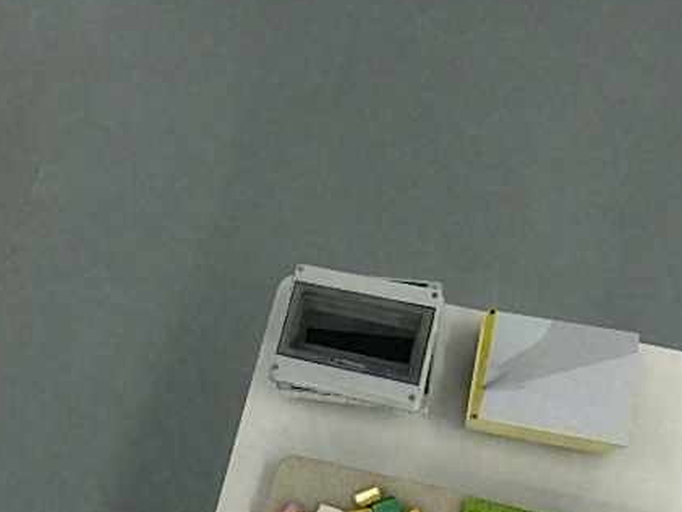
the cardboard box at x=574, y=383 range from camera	0.8 m
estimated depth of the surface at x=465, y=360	0.9 m
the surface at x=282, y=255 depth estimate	1.8 m
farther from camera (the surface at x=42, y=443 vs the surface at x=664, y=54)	the surface at x=664, y=54
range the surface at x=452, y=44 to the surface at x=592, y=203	0.6 m
